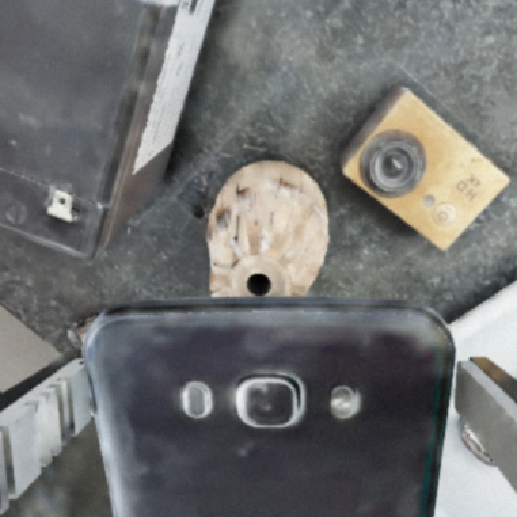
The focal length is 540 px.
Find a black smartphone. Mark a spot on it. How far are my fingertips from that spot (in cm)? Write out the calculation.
Where the fingertips would meet: at (274, 384), depth ≈ 11.5 cm
Black smartphone: at (194, 406), depth ≈ 11.0 cm
Ahead = object depth - fingertip depth = 11.0 - 11.5 = -0.5 cm
Right of the fingertips ≈ -1.6 cm
Down from the fingertips ≈ 0.4 cm
Distance = √(ahead² + right² + down²) = √((-0.5)² + (-1.6)² + 0.4²) = 1.7 cm
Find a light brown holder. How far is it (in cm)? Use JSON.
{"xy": [280, 238], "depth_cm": 19.9}
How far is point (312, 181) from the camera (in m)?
0.251
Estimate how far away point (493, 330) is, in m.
0.287
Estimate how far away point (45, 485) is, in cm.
43.7
